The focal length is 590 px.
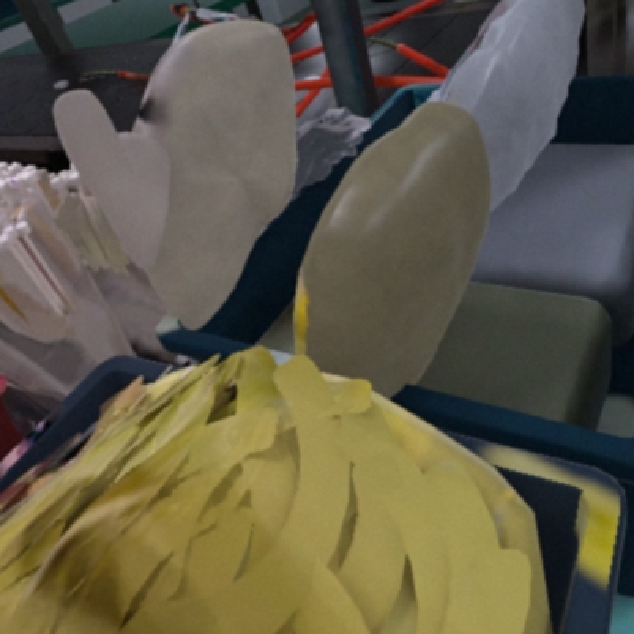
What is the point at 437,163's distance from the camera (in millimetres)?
183

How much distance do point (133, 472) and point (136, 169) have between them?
134 millimetres

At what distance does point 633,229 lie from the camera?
0.963ft

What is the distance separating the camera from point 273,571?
138 millimetres

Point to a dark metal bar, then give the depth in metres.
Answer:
(352,90), 0.522 metres

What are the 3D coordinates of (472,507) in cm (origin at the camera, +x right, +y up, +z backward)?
(4.1, -4.9, -15.5)

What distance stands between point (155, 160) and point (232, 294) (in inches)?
3.58

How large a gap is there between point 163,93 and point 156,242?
6.4 cm

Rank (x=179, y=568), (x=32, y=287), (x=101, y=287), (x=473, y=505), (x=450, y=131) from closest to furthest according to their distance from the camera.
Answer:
(x=179, y=568) → (x=473, y=505) → (x=450, y=131) → (x=32, y=287) → (x=101, y=287)

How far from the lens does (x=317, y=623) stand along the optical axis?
13.4 centimetres

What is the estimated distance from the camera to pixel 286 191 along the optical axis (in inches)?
11.34

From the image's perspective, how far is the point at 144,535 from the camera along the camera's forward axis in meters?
0.141

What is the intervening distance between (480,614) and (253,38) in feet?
0.745

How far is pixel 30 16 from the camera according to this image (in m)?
1.425

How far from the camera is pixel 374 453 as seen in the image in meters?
0.160

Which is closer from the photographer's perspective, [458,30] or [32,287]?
[32,287]

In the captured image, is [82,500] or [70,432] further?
[70,432]

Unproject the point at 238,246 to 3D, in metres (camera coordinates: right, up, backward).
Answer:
(-0.039, 0.036, -0.299)
